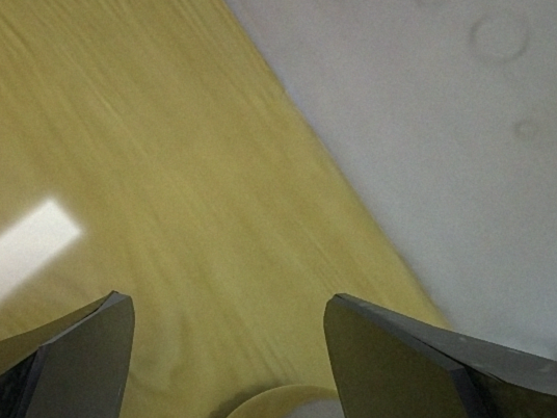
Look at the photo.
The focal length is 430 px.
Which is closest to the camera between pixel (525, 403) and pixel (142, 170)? Going with pixel (525, 403).
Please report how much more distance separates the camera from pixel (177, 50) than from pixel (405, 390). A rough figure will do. Around 22cm deeper.
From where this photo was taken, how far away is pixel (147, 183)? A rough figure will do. I'd estimate 26cm.
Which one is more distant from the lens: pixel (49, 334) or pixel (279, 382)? Pixel (279, 382) is further.
